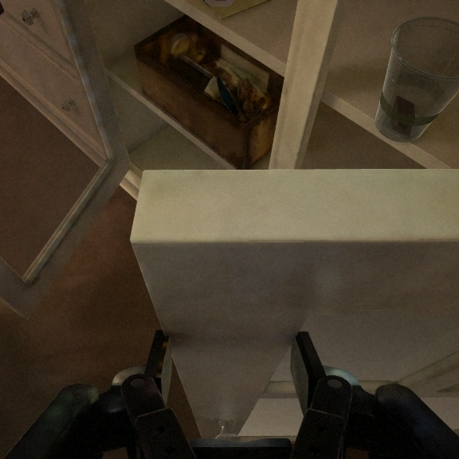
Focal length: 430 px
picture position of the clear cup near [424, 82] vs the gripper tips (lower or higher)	higher
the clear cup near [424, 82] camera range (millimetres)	404
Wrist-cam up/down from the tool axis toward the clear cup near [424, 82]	up
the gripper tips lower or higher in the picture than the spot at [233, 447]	higher
